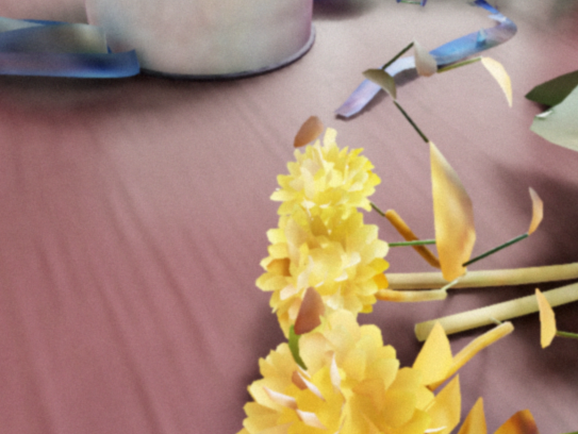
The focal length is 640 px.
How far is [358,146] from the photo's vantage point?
174 millimetres

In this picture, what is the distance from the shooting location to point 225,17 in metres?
0.187

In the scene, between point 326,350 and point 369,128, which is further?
point 369,128

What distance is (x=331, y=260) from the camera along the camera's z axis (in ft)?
0.323

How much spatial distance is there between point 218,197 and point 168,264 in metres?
0.024

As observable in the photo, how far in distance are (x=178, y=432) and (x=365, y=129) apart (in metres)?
0.102

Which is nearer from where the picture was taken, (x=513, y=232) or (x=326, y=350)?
(x=326, y=350)

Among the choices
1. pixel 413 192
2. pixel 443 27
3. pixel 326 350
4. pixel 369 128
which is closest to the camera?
pixel 326 350

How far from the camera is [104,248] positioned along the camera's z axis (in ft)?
0.465

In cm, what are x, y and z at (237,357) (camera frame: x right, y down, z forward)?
(-0.9, 2.6, 11.9)

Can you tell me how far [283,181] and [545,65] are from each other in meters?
0.147

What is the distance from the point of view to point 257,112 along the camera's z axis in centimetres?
18.7

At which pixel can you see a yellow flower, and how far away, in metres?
[324, 196], 0.105 metres

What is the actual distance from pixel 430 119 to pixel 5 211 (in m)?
0.113

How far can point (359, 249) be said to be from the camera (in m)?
0.098

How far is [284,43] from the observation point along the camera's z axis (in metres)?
0.204

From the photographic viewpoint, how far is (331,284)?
98 mm

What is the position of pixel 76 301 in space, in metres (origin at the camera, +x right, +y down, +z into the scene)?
(-0.040, 0.016, 0.130)
